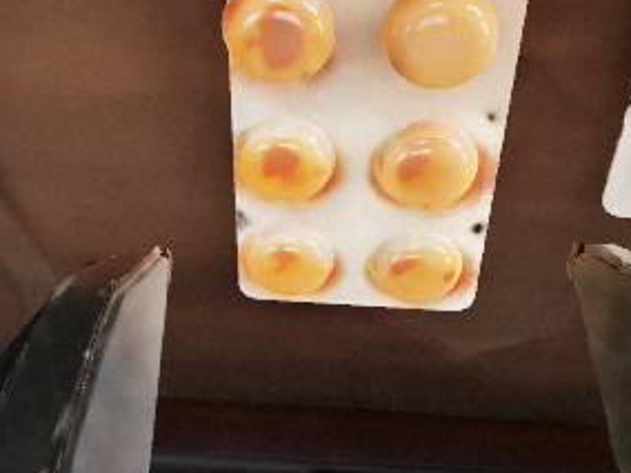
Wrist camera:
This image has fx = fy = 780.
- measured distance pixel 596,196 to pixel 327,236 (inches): 2
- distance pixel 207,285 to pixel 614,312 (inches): 3
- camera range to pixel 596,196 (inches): 5
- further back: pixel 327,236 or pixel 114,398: pixel 327,236
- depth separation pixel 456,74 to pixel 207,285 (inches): 2
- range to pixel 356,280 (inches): 6
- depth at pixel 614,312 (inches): 4
